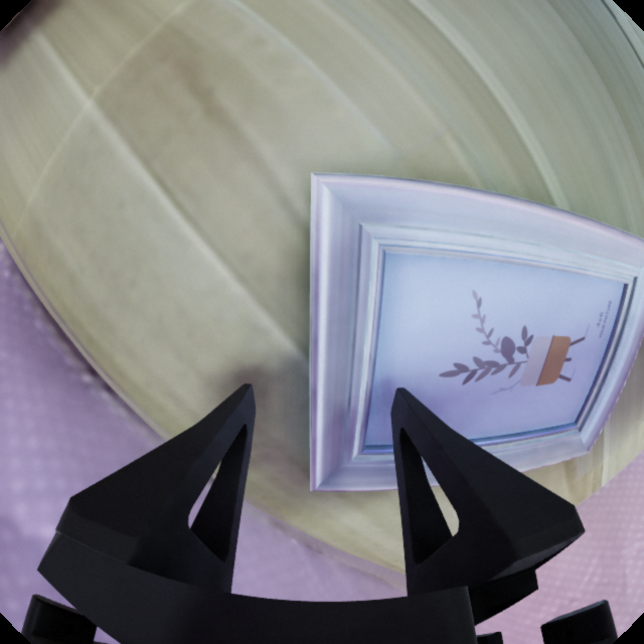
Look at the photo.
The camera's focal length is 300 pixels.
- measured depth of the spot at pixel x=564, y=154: 9.1 cm.
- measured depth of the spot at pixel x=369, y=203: 9.2 cm.
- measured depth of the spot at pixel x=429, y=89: 8.7 cm.
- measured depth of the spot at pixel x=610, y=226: 8.3 cm.
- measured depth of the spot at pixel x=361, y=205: 9.3 cm.
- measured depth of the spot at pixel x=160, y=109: 9.0 cm.
